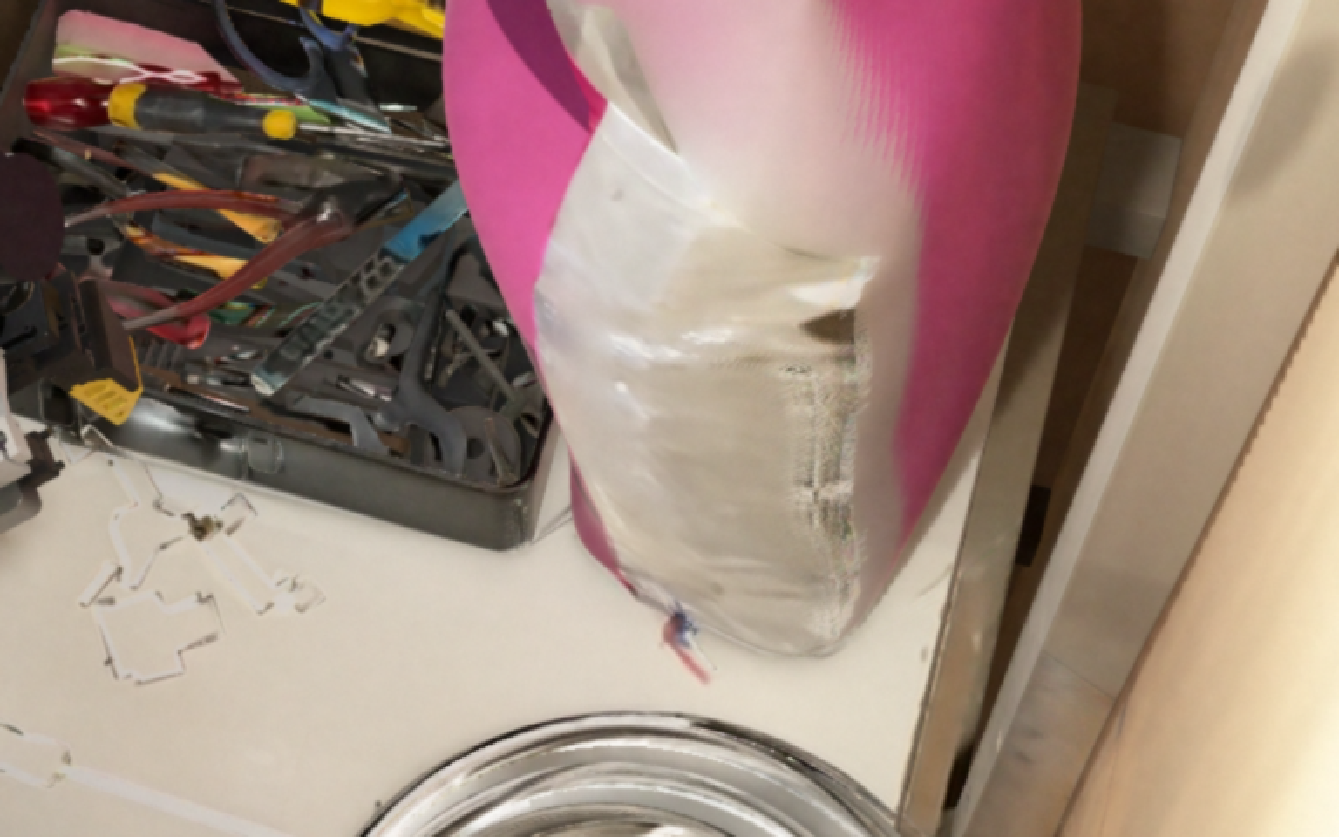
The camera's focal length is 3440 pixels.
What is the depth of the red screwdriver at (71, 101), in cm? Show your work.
Physical size ≈ 3.2 cm
Opposite edges: (71, 76), (71, 130)
Apparent size = 130 − 76 = 54 px
Depth = focal length × physical size / apparent size = 3440 × 3.2 / 54 = 203.9 cm
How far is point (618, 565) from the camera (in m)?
1.92
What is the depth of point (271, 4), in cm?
199.9
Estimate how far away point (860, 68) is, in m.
1.51
